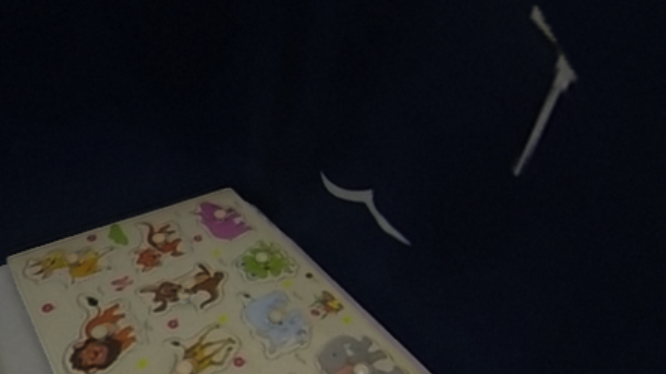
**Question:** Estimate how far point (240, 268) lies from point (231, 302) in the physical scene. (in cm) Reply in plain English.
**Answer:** The real-world distance between point (231, 302) and point (240, 268) is approximately 4 centimetres.

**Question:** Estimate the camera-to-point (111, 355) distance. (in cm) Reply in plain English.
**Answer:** Measured from the camera, point (111, 355) is 34 centimetres away.

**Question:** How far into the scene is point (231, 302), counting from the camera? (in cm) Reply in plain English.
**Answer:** Seen from the camera, point (231, 302) lies at a depth of 40 centimetres.

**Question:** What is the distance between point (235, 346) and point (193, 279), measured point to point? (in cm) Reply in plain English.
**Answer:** Between point (235, 346) and point (193, 279), the distance is 8 centimetres.

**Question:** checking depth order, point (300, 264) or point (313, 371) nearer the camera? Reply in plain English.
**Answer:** Of the two, point (300, 264) and point (313, 371), the one nearest the camera is point (313, 371).

